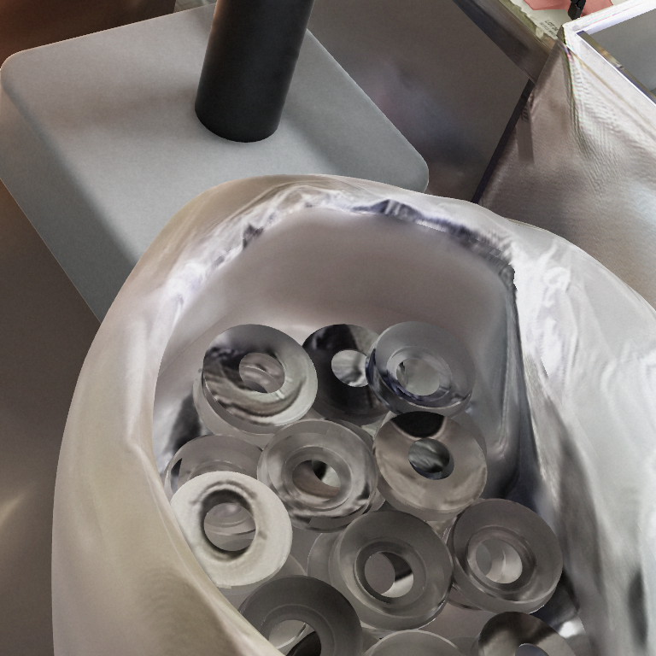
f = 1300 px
- From this vantage point, how far off is pixel (557,336)?
[A] 206 centimetres [B] 91 centimetres [C] 61 centimetres [D] 137 centimetres
- [D]
- Which is nearer in depth, the thick grey ring at (422,541) or pixel (57,19)?
[A] the thick grey ring at (422,541) [B] pixel (57,19)
- [A]
- If you measured from the camera, would pixel (8,0) or pixel (583,571) be closer?
[A] pixel (8,0) [B] pixel (583,571)
- [B]
